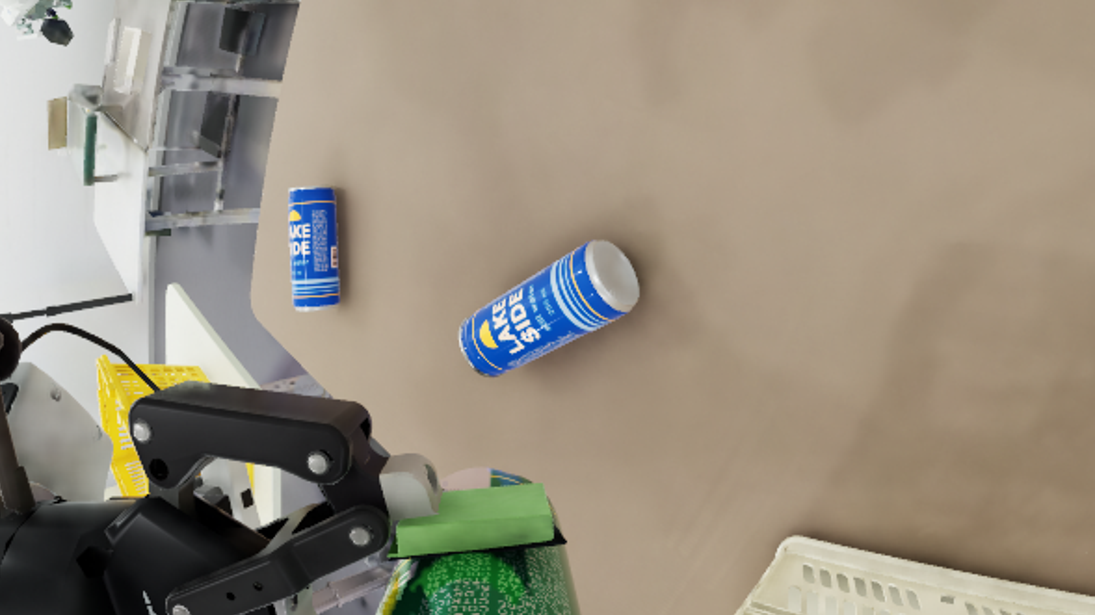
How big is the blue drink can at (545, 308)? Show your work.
Real span ≈ 14.1 cm
Edges: (461, 351), (631, 265)
Span in the image = √((631 - 461)² + (351 - 265)²) = 191 px
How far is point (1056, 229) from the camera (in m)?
0.20
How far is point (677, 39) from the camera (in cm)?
33.1
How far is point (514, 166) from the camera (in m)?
0.44
